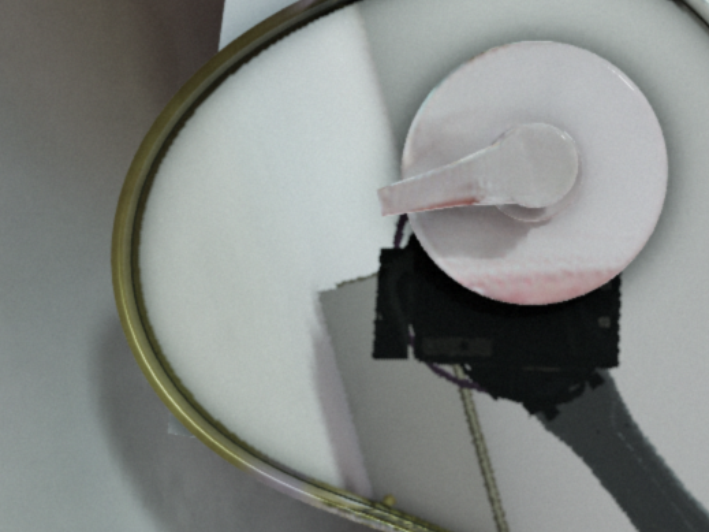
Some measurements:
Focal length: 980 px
the point at <247, 80> range from camera: 29.9 cm
the point at <247, 80> to the point at <575, 142> straight line: 10.0 cm
estimated 3D distance, the point at <409, 118> to the point at <320, 417>: 9.4 cm
the point at <555, 307> distance from viewpoint: 28.7 cm
the point at <320, 417> range from camera: 29.8 cm
point-to-point distance the point at <433, 58>–the point at <555, 307>: 8.1 cm
